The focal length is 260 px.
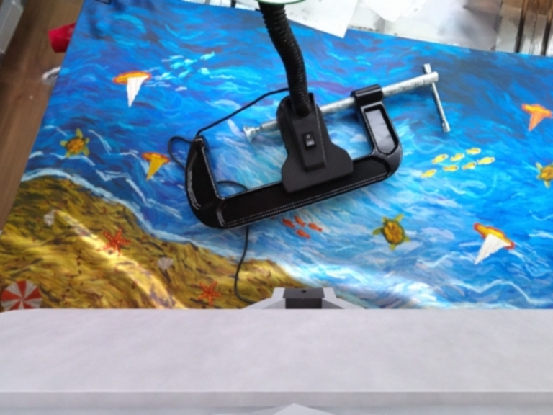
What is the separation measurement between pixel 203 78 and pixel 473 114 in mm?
407

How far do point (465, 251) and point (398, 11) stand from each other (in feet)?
1.23

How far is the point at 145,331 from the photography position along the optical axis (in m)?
0.07

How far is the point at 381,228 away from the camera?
35.6 centimetres

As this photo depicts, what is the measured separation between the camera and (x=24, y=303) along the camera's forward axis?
406 millimetres

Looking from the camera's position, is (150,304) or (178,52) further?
(178,52)

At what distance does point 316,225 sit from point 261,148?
0.14m

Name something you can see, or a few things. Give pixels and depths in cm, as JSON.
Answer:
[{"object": "desk lamp", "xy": [303, 158], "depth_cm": 32.2}, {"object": "black lamp power cord", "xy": [209, 126], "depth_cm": 37.0}]

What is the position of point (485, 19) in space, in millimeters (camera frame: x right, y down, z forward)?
(323, -288, 364)

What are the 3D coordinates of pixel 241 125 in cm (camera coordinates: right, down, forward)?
(-4.7, -12.2, 39.4)

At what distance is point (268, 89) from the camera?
39.4 cm

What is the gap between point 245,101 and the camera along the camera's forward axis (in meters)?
0.40

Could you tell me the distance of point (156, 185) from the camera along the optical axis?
1.312 feet

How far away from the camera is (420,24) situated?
1.230 ft

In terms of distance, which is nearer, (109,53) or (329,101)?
(329,101)

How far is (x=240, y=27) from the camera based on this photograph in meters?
0.41

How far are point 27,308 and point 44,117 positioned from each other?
274 millimetres

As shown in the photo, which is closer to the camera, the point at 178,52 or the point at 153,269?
the point at 153,269
